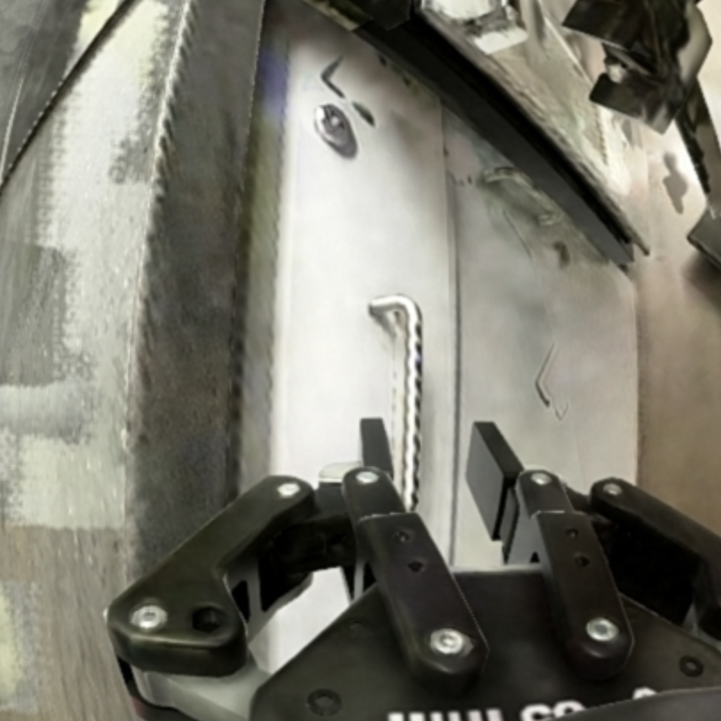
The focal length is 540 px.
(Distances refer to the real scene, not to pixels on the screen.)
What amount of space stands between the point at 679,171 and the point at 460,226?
0.716 meters

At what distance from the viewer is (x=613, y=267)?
25.85 inches

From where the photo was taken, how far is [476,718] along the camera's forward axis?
62mm

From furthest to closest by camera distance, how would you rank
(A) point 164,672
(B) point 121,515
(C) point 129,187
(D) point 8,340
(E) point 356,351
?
(D) point 8,340
(E) point 356,351
(C) point 129,187
(B) point 121,515
(A) point 164,672

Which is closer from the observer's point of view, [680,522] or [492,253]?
[680,522]

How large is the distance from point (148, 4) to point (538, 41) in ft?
0.995

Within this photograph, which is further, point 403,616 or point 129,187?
point 129,187

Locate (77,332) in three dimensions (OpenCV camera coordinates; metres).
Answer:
(-0.108, -0.012, 0.187)

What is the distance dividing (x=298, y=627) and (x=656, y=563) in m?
0.162

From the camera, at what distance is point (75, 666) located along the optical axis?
17.3cm

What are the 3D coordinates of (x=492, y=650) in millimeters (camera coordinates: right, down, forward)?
(22, 46, 75)

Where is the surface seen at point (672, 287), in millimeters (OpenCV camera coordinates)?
(527, -130, 802)

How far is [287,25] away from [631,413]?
653mm

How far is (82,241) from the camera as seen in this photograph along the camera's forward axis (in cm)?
19.7

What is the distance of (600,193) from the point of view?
484mm

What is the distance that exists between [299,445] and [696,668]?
7.04 inches

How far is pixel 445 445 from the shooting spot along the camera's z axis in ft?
1.014

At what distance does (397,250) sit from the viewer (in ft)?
0.946

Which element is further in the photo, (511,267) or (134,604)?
(511,267)

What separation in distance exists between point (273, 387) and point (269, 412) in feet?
0.034

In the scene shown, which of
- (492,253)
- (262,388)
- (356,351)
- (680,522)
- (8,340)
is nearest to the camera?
(680,522)

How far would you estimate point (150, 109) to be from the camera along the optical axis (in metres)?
0.167

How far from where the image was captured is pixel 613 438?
604 millimetres
